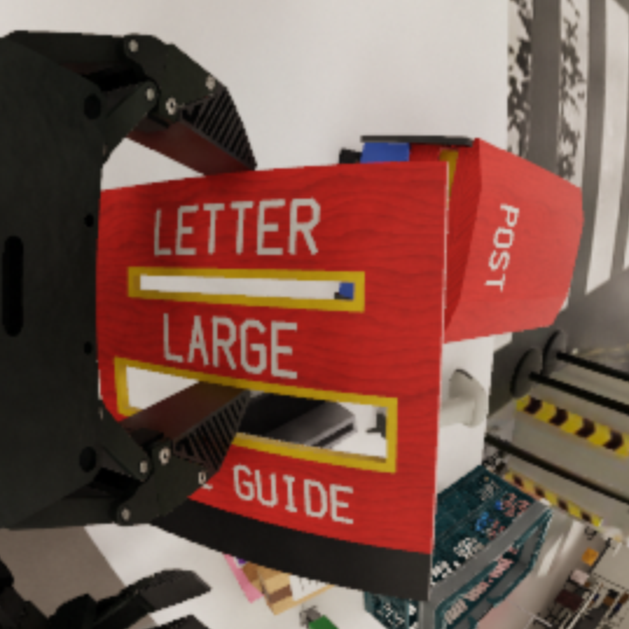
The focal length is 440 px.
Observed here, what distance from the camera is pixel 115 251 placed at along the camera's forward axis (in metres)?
0.221

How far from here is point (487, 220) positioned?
27.5 cm

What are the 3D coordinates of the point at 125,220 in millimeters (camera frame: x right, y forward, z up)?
(-103, 217, 47)

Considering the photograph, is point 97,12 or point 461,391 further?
point 461,391

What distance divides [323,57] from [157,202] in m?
0.247

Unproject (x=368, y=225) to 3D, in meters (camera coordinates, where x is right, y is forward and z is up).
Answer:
(0.020, 0.162, 0.034)

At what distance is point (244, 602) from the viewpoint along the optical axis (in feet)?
1.661

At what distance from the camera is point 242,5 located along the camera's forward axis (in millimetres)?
298

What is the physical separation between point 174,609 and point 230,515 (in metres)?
0.381

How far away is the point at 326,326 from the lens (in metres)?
0.172

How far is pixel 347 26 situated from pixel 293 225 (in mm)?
298

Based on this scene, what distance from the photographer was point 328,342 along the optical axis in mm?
172

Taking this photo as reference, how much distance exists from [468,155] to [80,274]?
262mm

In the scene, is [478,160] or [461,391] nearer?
[478,160]

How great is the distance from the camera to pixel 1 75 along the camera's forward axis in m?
0.052

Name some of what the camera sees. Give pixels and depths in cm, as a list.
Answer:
- dark teal crate (461,576): 53.3 cm
- size guide (398,319): 16.0 cm

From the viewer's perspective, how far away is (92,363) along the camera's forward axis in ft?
0.272

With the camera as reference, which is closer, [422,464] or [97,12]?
[422,464]
